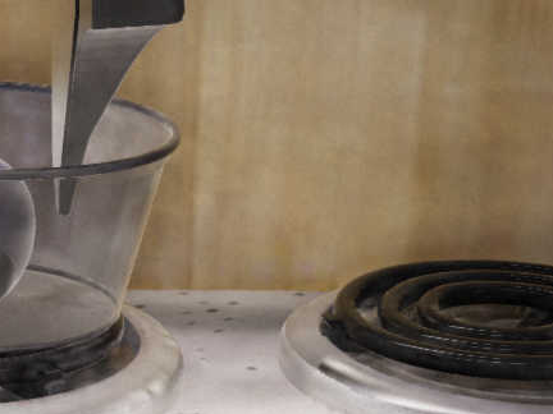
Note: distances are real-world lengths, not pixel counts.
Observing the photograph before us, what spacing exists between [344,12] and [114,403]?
16.8 cm

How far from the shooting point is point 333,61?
0.654m

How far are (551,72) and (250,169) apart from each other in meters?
0.098

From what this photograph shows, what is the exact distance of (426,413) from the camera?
54.8 cm

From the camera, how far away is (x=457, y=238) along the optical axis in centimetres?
67.7

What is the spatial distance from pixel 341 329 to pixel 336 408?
0.032 metres

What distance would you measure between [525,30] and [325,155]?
72 millimetres

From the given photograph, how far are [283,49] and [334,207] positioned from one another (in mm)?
53

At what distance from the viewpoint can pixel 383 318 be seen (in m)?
0.594

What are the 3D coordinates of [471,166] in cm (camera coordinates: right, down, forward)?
(6.1, -1.2, 67.1)

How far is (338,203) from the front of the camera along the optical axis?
666mm

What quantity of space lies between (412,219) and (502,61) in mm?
56

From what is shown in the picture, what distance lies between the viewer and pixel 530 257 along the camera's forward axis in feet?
2.241

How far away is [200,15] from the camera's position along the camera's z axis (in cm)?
64.3

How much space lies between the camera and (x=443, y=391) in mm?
555

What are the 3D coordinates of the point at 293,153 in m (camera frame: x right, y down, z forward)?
(0.005, -0.016, 0.660)

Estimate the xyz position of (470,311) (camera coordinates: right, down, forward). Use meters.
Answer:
(0.058, 0.031, 0.639)

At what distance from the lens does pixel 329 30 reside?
0.651 m
